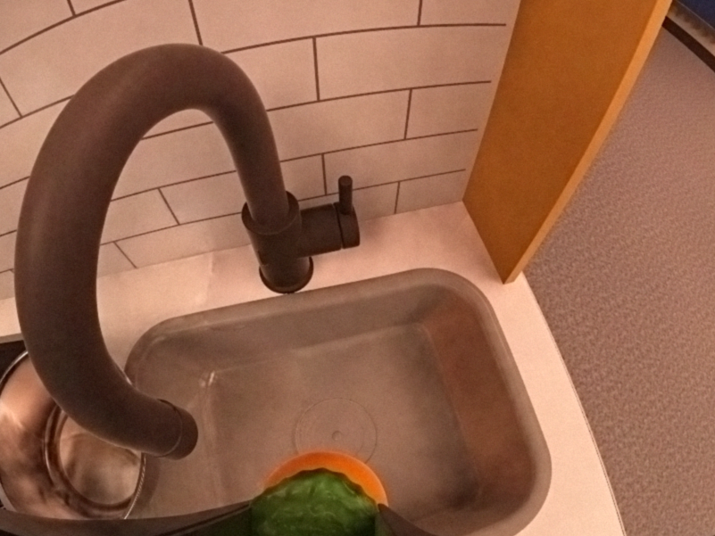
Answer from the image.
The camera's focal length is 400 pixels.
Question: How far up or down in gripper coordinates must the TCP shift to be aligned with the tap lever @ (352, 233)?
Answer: up 4.1 centimeters

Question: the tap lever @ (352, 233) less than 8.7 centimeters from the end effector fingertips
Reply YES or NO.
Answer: NO

